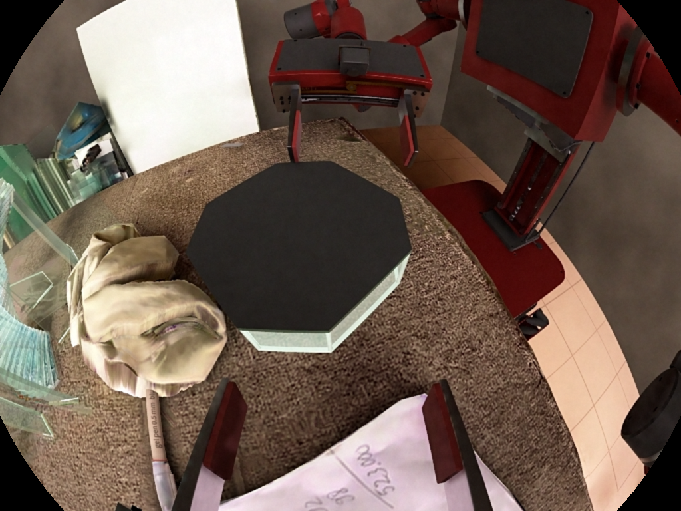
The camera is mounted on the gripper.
**Question:** Could you estimate how far the octagonal container at [319, 263] is from the camera?
(1) 10cm
(2) 15cm
**Answer:** (2)

**Question:** Which of the beige cloth rag at [109, 295] and pixel [237, 280] has the smaller distance to the fingertips?
(1) pixel [237, 280]
(2) the beige cloth rag at [109, 295]
**Answer:** (1)

**Question:** what sideways move puts the gripper in line with the octagonal container at [319, 263]? A rough figure will do.
**Answer:** 1cm left

**Question:** What's the distance from the claw tips to pixel [402, 223]?
(1) 24cm
(2) 12cm
(3) 6cm
(4) 51cm
**Answer:** (2)

**Question:** In the tool frame, what's the up-or-down component of the offset to the octagonal container at [319, 263] from the tool axis?
(1) 3cm up
(2) 3cm down
**Answer:** (1)

**Question:** What direction, left or right, puts the gripper in line with pixel [212, 279]?
(1) right
(2) left
**Answer:** (2)

